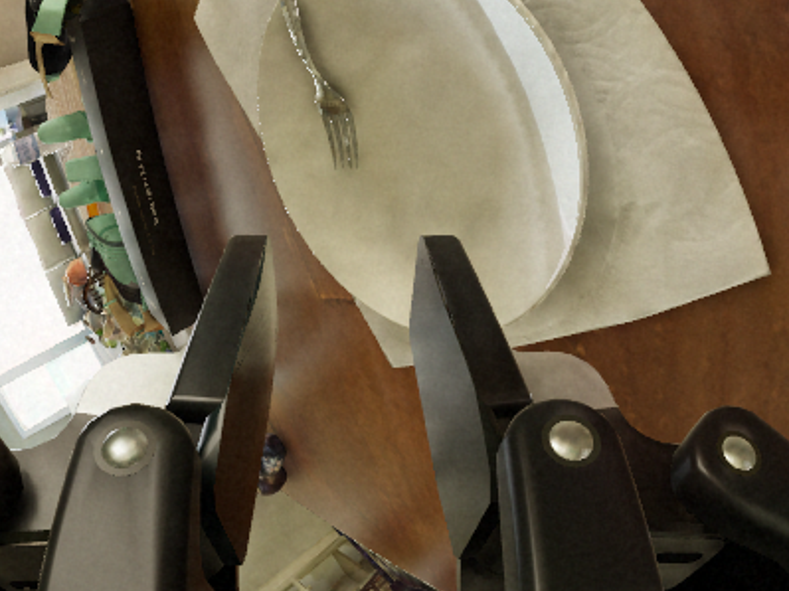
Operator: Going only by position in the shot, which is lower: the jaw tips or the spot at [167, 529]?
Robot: the spot at [167, 529]
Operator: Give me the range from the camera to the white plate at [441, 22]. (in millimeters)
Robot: about 201mm
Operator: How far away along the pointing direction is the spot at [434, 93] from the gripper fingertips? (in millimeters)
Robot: about 169mm
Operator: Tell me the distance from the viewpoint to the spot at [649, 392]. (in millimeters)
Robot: about 201mm
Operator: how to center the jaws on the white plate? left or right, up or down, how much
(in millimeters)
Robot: right 49mm, up 36mm
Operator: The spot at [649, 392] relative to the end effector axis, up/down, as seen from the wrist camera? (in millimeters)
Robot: down 124mm
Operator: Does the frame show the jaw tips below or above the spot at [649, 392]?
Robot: above
